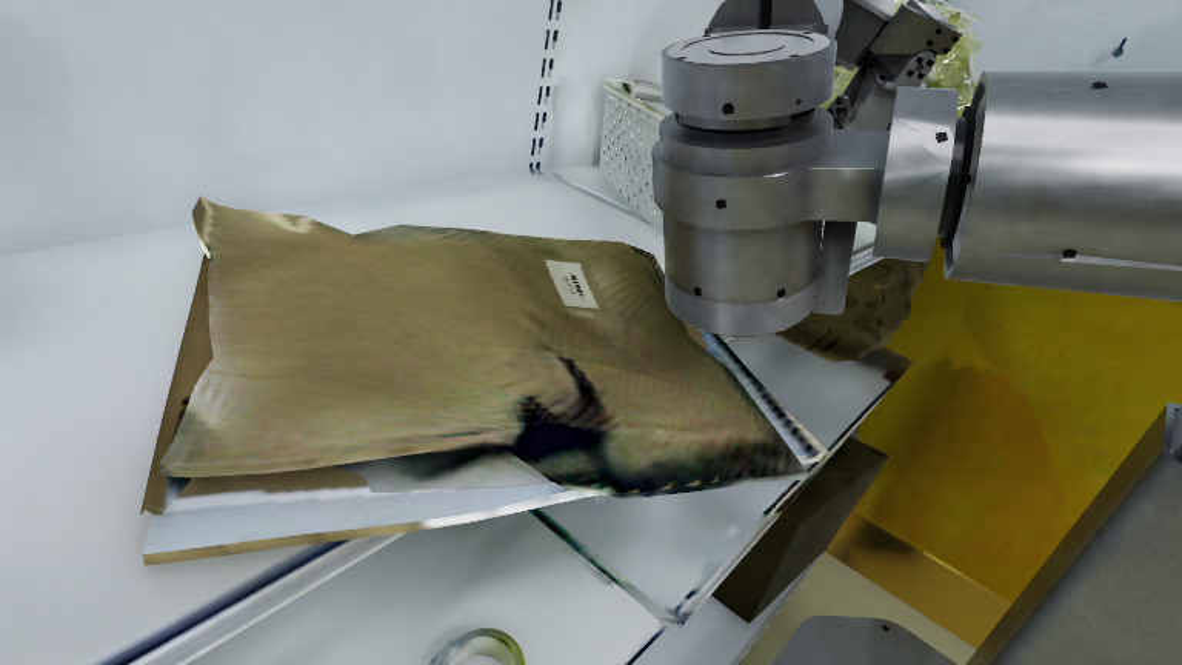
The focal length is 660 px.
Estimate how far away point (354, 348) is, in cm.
31.4
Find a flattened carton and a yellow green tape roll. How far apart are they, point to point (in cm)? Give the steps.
Flattened carton: at (302, 502), depth ~ 25.5 cm
Yellow green tape roll: at (488, 642), depth ~ 66.1 cm
Difference across the image ~ 24.4 cm
Depth difference = 66.1 - 25.5 = 40.6 cm
Straight-line distance = sqrt(difference across the image**2 + depth difference**2) = sqrt(24.4**2 + 40.6**2) = 47.4 cm
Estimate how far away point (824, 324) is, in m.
1.31
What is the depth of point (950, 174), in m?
0.22
